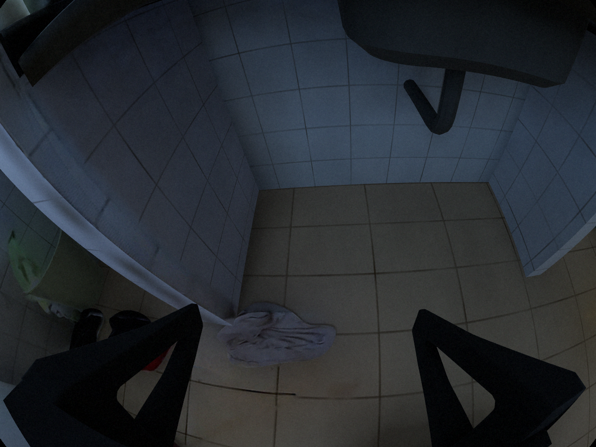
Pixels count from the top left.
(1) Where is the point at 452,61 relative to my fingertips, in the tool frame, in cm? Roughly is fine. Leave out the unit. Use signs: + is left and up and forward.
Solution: [-19, 19, 24]
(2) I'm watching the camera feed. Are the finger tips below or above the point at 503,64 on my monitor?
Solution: below
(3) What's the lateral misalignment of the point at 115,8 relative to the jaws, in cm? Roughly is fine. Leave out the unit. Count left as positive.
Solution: 15
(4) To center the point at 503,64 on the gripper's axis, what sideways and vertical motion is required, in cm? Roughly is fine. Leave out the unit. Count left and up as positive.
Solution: [-27, 20]
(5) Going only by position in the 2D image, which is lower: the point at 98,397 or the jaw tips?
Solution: the point at 98,397
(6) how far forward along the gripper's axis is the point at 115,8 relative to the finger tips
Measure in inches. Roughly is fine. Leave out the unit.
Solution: 3
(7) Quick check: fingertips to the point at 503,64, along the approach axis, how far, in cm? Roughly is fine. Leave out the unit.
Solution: 21
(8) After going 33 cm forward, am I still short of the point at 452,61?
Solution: nope
